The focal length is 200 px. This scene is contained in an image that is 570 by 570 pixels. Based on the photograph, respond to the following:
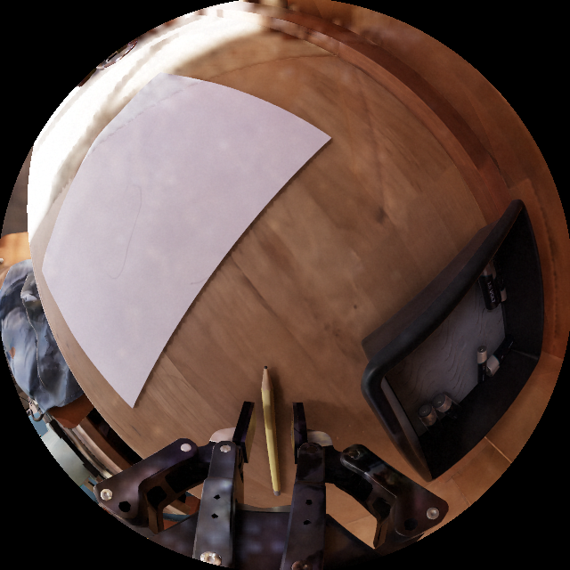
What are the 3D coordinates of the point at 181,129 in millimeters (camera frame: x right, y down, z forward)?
(-78, -116, 102)

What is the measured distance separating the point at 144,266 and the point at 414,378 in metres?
0.21

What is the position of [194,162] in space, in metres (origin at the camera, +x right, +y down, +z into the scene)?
(-0.060, -0.081, 0.105)

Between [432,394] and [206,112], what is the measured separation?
285 mm

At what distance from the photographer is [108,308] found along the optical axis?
115 mm

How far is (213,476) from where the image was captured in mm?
49

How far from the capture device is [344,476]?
2.33 inches

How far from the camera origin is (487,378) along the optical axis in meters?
0.11

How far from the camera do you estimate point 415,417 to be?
0.389ft

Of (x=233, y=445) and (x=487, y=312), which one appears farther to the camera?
(x=487, y=312)

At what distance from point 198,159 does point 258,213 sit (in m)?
0.06

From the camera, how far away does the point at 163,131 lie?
4.02 inches

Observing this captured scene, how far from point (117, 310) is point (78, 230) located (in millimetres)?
97

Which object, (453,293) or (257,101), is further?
(257,101)

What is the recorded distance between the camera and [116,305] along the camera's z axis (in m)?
0.12

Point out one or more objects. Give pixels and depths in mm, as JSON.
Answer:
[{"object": "battery", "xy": [426, 414], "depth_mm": 105}, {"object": "black tray", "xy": [430, 344], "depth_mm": 112}, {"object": "yellow pencil", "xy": [269, 420], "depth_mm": 115}]

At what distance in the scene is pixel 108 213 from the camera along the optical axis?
0.11 metres
